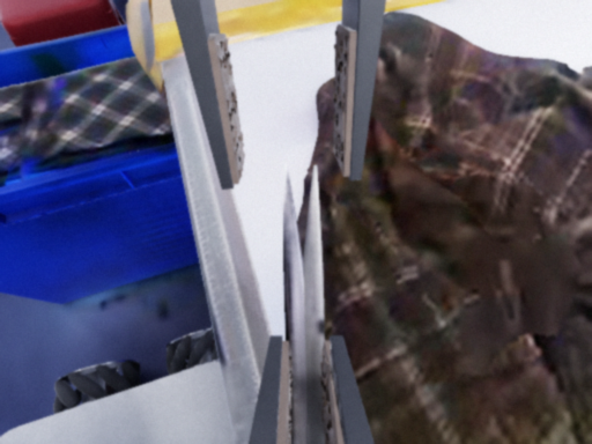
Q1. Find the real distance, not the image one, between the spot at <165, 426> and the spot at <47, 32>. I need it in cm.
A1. About 114 cm.

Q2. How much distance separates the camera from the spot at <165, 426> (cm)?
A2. About 59 cm.

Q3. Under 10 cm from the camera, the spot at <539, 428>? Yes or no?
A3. No.

